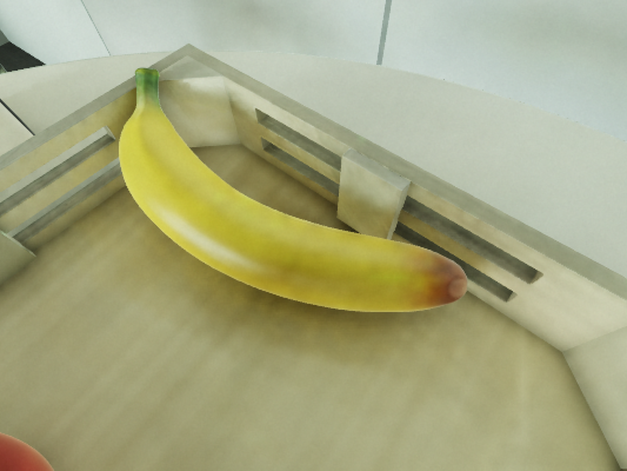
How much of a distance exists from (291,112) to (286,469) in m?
0.152

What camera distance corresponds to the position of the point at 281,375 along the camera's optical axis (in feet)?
0.504

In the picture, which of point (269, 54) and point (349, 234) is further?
point (269, 54)

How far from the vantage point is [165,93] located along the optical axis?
19.0 centimetres

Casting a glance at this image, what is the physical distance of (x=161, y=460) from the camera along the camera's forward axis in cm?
13.7

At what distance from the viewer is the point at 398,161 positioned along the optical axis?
0.498 ft

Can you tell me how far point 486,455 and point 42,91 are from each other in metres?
0.362

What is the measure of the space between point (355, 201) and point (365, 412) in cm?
9.3

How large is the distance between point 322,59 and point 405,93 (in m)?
0.073

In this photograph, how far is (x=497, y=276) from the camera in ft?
0.500

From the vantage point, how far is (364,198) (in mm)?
166

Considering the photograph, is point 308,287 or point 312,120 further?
point 312,120

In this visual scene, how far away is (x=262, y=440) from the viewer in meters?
0.141

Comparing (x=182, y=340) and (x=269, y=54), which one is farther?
(x=269, y=54)

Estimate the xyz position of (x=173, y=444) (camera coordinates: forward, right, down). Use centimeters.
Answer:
(14.0, -5.6, 8.4)

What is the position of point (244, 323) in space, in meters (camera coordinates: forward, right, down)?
(0.166, -0.033, 0.041)

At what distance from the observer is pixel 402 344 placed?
0.160 metres
